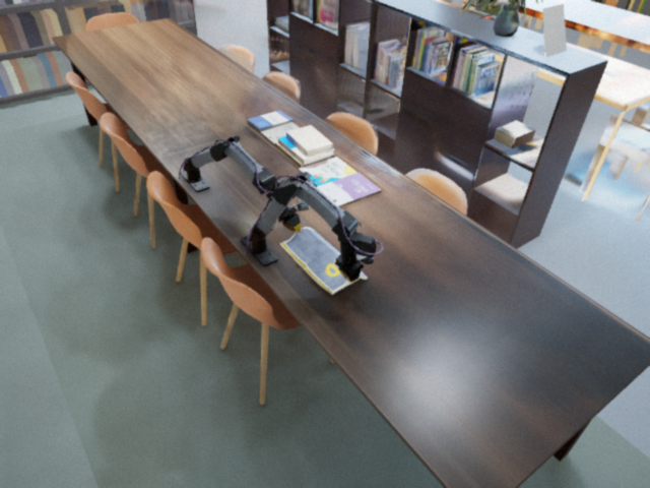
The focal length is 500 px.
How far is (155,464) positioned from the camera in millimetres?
2130

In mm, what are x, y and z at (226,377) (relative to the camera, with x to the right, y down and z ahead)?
(-482, 657, 2465)

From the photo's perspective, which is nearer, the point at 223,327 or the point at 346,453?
the point at 346,453

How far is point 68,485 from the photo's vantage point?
2.053 m

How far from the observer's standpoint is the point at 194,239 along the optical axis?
2370 mm

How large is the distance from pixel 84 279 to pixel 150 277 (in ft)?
1.249

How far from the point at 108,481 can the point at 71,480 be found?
0.494 feet

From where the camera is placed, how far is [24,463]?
2.118 meters

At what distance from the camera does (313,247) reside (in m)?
2.043

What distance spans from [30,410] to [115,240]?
1212 mm

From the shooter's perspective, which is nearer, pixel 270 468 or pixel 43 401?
pixel 270 468

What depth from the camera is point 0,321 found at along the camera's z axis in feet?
8.838

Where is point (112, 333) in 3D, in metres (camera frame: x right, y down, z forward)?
(-1.125, 0.475, 2.651)

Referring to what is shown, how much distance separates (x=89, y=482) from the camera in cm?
206.5

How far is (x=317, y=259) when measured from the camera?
6.556 ft

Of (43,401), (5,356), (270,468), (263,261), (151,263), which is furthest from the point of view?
(151,263)

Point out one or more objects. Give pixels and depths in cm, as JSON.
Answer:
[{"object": "chair", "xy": [258, 302], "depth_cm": 191.6}]

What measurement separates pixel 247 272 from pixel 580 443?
66.85 inches
